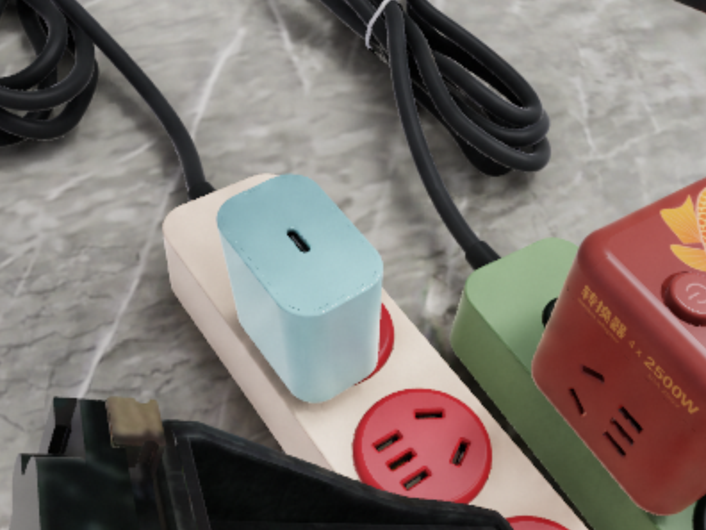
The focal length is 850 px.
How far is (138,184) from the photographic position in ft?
1.044

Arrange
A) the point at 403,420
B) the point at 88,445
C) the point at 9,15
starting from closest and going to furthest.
the point at 88,445, the point at 403,420, the point at 9,15

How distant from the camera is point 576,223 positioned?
1.043ft

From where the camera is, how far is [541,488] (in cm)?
21.6

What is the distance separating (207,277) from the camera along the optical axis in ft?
0.838

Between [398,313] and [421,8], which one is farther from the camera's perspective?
[421,8]

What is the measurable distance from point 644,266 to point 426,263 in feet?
0.402

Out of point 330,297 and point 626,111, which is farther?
point 626,111

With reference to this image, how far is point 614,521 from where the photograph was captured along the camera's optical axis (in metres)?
0.227

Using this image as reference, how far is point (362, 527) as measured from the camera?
15.4cm

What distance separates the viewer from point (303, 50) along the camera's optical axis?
1.226ft

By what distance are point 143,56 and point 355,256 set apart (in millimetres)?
201

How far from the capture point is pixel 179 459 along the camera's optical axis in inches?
4.85

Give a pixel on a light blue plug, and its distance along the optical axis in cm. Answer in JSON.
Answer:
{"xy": [330, 302], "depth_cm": 19.5}

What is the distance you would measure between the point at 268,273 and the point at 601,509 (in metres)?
0.116

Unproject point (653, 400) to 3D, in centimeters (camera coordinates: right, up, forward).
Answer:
(6.8, -3.1, 18.5)

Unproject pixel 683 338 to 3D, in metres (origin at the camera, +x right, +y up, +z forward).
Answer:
(0.070, -0.016, 0.174)

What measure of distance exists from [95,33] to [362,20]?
104 millimetres
